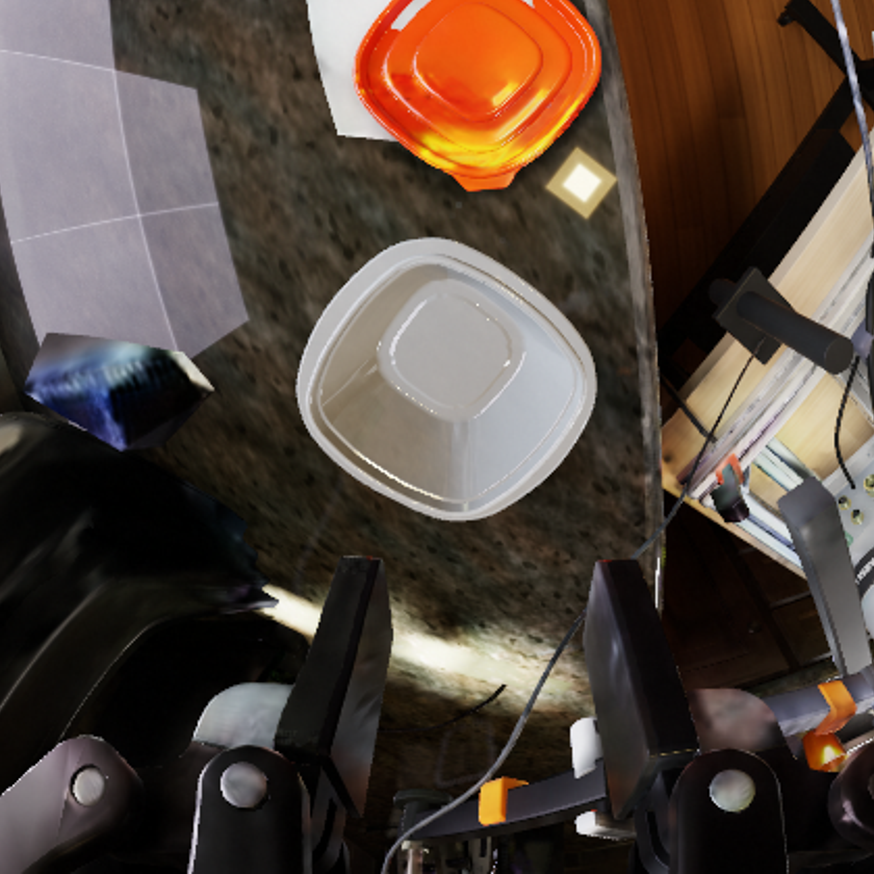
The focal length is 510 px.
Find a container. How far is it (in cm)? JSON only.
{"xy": [421, 381], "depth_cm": 39.6}
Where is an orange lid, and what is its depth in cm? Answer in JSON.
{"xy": [504, 65], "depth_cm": 30.6}
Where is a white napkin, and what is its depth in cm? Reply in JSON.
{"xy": [338, 11], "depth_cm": 29.4}
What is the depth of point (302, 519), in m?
0.45
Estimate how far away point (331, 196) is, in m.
0.35
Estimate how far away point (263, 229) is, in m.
0.35
